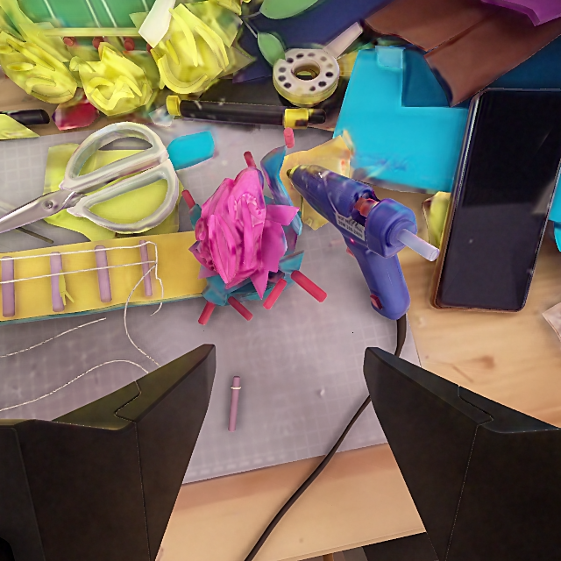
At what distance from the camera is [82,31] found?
0.22 meters

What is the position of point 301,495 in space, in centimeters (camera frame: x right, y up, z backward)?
(1.6, -16.3, -22.4)

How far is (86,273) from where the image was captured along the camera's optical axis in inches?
8.56

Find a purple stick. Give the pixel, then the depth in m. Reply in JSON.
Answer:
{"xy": [234, 407], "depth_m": 0.223}

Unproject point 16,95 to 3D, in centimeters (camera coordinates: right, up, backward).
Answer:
(-23.3, 16.2, -26.0)

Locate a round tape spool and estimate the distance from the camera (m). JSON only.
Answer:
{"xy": [315, 60], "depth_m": 0.244}

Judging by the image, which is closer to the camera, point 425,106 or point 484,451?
point 484,451

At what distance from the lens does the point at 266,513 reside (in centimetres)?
22.2

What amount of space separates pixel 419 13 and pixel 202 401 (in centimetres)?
30.3

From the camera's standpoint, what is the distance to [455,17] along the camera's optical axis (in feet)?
0.71

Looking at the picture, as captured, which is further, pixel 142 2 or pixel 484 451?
pixel 142 2

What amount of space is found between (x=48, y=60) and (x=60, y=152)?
0.214 ft

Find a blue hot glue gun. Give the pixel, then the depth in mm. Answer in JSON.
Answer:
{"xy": [376, 243], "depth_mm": 166}

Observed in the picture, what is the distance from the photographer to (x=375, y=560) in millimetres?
232

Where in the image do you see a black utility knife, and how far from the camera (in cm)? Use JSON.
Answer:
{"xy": [201, 110], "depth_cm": 25.1}

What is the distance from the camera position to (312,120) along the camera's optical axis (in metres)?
0.25

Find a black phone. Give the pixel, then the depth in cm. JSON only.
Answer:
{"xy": [495, 268], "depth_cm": 23.2}

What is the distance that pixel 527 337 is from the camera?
0.24 metres

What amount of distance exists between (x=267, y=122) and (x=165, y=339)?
0.660 feet

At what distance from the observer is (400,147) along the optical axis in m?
0.23

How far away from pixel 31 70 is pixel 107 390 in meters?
0.25

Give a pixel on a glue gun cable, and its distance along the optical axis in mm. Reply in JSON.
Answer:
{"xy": [252, 552], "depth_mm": 213}

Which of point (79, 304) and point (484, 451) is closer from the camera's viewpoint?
point (484, 451)
